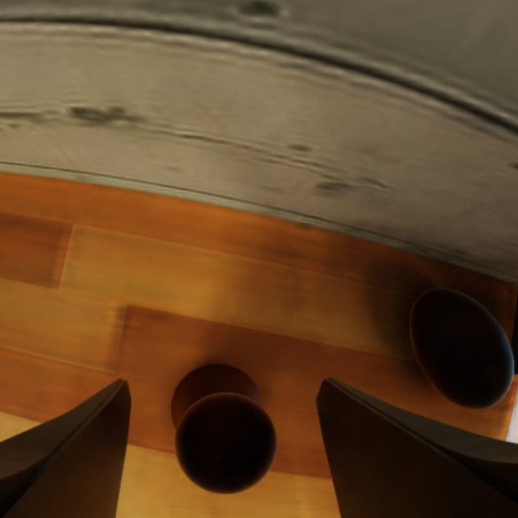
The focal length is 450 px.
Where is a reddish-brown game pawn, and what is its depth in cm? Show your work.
Location: (203, 419)
Edges: (175, 433), (272, 423)
Apparent span = sqrt((272 - 175)**2 + (433 - 423)**2) = 98 px
Actual span ~ 2.8 cm
Distance from the camera = focal length * actual span / apparent span = 450 * 2.8 / 98 = 12.9 cm
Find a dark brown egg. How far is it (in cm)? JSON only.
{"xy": [447, 316], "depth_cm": 15.9}
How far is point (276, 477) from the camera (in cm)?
18.9
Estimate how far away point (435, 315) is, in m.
0.162
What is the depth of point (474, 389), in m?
0.155
